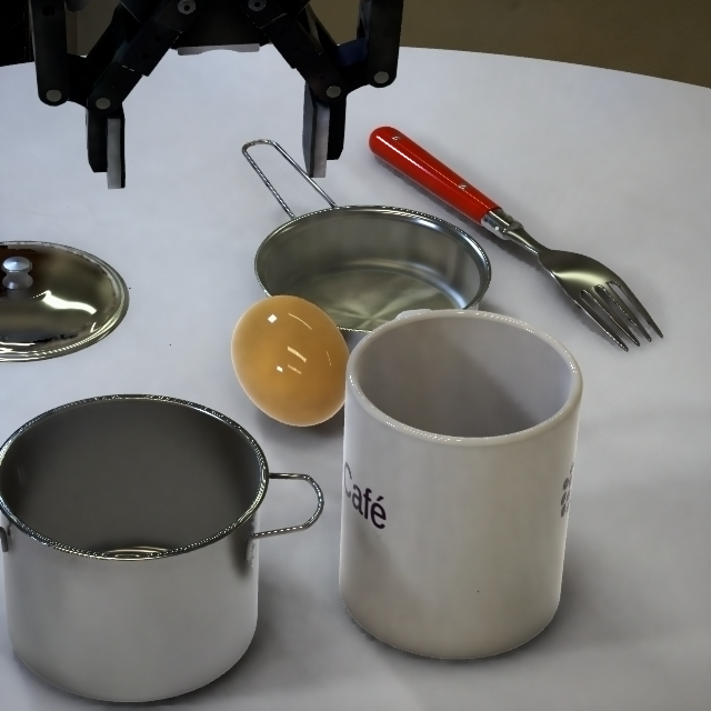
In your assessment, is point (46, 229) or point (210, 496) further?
point (46, 229)

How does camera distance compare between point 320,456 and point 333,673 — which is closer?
point 333,673

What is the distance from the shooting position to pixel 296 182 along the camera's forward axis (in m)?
1.241

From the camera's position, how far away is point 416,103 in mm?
1307

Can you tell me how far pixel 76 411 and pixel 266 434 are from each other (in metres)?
0.124

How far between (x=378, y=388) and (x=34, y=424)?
12.3 cm

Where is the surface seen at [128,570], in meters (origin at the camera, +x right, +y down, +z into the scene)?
(-0.076, 0.072, 0.907)

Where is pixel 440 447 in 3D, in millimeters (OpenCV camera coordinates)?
(29, 31, 916)

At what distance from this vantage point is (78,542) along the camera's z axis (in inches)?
39.61

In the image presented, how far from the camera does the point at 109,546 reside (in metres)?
1.012

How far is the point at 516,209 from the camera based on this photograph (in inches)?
48.39

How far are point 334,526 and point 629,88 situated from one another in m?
0.381

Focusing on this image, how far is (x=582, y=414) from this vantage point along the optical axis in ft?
3.603

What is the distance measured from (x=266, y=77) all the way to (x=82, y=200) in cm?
14.5

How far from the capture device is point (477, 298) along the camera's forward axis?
1.117 metres

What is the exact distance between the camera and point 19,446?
37.68 inches

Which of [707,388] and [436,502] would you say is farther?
[707,388]

